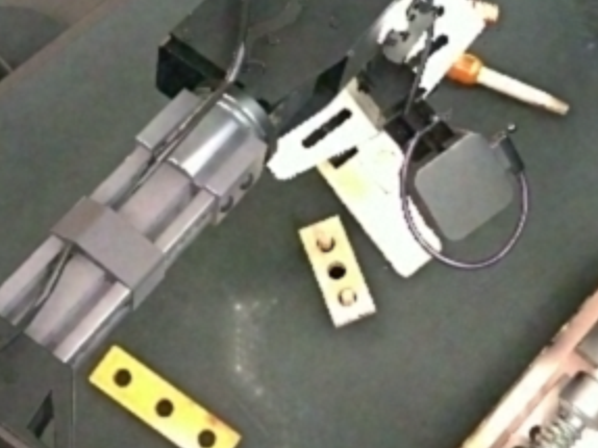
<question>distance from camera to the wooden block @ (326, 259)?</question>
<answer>The wooden block @ (326, 259) sits about 33.5 in away.</answer>
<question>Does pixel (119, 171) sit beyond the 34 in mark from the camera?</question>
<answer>no</answer>
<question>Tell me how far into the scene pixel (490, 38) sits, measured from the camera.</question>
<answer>Pixel (490, 38) sits about 35.3 in away.</answer>
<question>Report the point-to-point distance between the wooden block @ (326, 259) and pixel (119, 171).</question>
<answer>My estimate is 13.4 in.</answer>
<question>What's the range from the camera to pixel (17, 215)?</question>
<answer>35.4 in from the camera.</answer>
